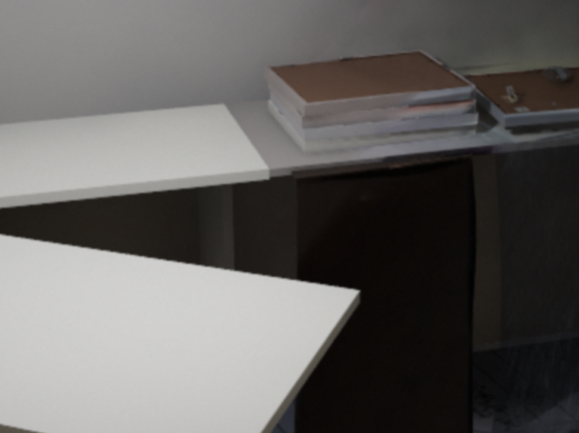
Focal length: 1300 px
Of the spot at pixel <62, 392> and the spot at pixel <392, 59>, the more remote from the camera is the spot at pixel <392, 59>.
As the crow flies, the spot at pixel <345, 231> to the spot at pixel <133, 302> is 77 cm.
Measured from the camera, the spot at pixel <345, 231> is 293 cm away.
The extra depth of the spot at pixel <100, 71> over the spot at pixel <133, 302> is 90 cm.
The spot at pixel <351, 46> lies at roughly 333 cm from the camera.
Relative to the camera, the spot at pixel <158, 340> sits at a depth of 216 cm.
